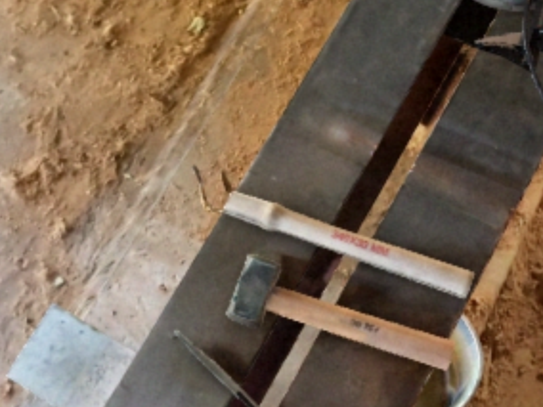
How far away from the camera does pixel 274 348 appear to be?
1.402 metres

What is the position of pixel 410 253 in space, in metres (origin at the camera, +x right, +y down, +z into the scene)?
(0.177, 0.065, 1.182)

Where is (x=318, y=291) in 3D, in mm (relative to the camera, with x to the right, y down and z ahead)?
(72, 141, 1430)

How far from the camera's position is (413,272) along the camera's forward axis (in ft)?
3.840

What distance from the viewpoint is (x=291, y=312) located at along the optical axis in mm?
1154

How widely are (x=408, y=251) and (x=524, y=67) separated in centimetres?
29.0

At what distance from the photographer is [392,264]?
1.176 m

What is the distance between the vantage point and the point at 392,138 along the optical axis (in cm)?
151.3

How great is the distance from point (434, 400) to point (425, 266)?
754mm

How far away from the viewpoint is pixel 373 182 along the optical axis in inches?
58.57

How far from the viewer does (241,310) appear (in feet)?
3.747

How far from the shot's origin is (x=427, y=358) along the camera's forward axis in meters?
1.132

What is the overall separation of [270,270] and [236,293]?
54 mm
